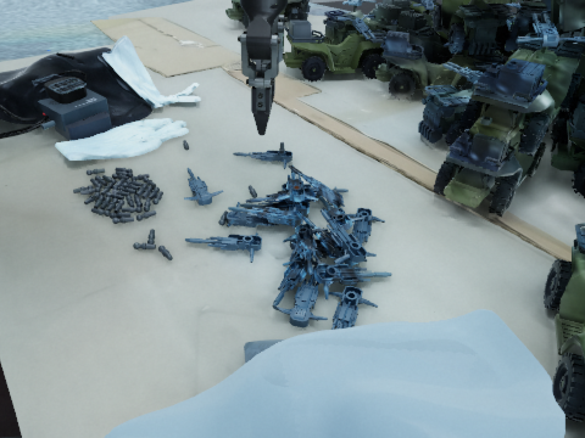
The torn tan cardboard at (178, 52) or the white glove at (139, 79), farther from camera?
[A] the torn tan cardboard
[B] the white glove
[A]
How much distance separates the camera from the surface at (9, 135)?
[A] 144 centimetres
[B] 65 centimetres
[B]
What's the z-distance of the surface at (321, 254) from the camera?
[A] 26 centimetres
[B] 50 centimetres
[B]
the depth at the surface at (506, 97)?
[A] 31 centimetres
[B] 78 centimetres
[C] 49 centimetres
[C]
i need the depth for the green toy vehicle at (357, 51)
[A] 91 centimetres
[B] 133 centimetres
[A]
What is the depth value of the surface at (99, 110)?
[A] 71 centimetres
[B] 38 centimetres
[A]
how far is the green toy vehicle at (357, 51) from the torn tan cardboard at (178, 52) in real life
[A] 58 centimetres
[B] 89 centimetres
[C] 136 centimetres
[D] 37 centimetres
[D]
